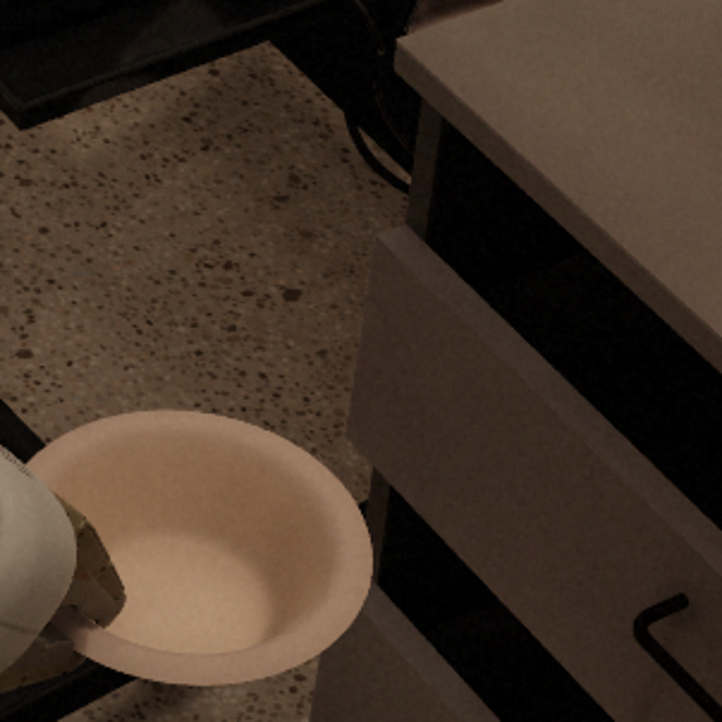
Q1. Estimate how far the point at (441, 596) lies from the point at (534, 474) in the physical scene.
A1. Approximately 0.27 m.

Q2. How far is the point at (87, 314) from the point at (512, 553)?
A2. Approximately 1.06 m.

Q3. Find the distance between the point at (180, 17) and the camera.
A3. Approximately 1.72 m.

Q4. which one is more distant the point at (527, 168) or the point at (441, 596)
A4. The point at (441, 596).

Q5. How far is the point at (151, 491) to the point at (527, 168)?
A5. Approximately 0.24 m.

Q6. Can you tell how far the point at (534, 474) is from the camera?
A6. Approximately 1.45 m.

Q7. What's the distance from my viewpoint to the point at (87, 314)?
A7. Approximately 2.50 m.

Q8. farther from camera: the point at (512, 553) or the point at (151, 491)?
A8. The point at (512, 553).

